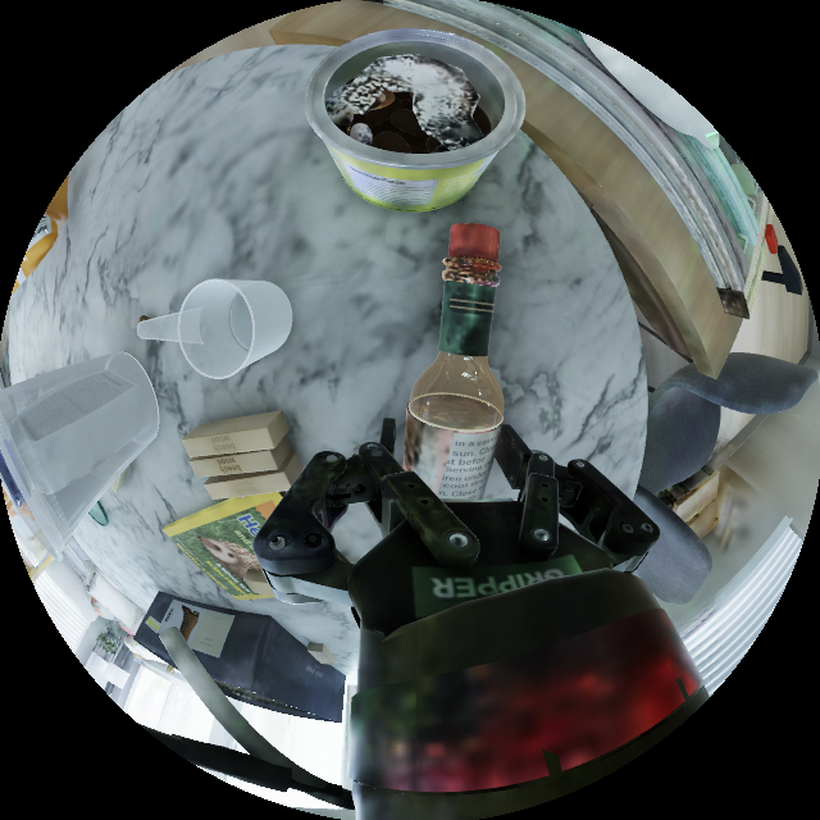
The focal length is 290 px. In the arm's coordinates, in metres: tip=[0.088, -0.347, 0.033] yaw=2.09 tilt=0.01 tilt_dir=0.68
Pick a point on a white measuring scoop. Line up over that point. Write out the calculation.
White measuring scoop: pixel (235, 309)
Where the gripper would land: (443, 425)
Error right in the picture ≈ -0.133 m
Error up in the picture ≈ 0.068 m
Picture right, in the arm's axes = (cos(yaw), sin(yaw)) = (cos(2.09), sin(2.09)) = (-0.496, 0.868)
Picture up, in the arm's axes = (-sin(yaw), cos(yaw)) = (-0.868, -0.496)
Move = error right × picture right + error up × picture up = -0.133 × (-0.496, 0.868) + 0.068 × (-0.868, -0.496) = (0.007, -0.149) m
Target = tip + move = (0.088, -0.347) + (0.007, -0.149) = (0.095, -0.496) m
Length of the move = √(0.007² + (-0.149)²) = 0.149 m
Lined up to begin with (within 0.02 m)? 0.149 ≥ 0.02, so no
